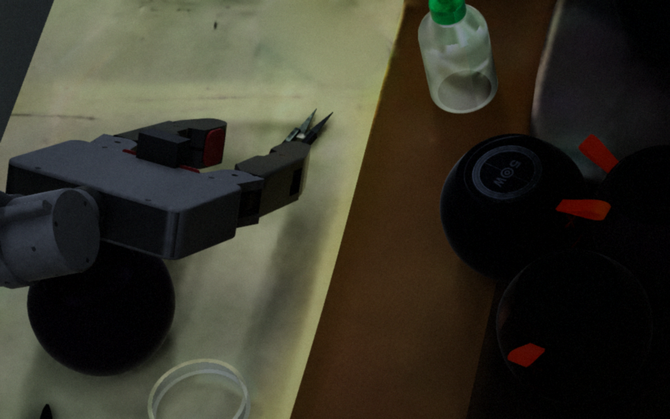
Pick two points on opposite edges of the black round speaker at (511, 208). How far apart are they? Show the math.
Physical size ≈ 13.1 cm
Opposite edges: (456, 254), (571, 159)
Size in the image = √((571 − 456)² + (254 − 159)²) = 149 px
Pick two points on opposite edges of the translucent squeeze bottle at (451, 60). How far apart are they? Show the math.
Physical size ≈ 6.5 cm
Opposite edges: (424, 67), (492, 52)
Size in the image = √((492 − 424)² + (67 − 52)²) = 70 px
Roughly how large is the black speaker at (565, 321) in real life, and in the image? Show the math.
Physical size ≈ 13.1 cm
Opposite edges: (504, 291), (644, 361)
Size in the image = √((644 − 504)² + (361 − 291)²) = 157 px
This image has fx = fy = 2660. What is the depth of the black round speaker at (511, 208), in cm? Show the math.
Depth = focal length × physical size ÷ size in the image = 2660 × 13.1 ÷ 149 = 233.9 cm
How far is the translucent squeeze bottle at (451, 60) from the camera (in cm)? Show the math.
Depth = focal length × physical size ÷ size in the image = 2660 × 6.5 ÷ 70 = 247.0 cm
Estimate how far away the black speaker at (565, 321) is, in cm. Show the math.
Depth = focal length × physical size ÷ size in the image = 2660 × 13.1 ÷ 157 = 221.9 cm
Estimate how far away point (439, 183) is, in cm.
245.6
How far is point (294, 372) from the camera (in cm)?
235.7
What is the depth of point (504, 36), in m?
2.563
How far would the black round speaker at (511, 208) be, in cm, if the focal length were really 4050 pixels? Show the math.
Depth = focal length × physical size ÷ size in the image = 4050 × 13.1 ÷ 149 = 356.1 cm
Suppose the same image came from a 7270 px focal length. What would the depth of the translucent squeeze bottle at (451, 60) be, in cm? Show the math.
Depth = focal length × physical size ÷ size in the image = 7270 × 6.5 ÷ 70 = 675.1 cm
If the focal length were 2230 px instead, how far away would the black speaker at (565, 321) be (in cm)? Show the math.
Depth = focal length × physical size ÷ size in the image = 2230 × 13.1 ÷ 157 = 186.1 cm
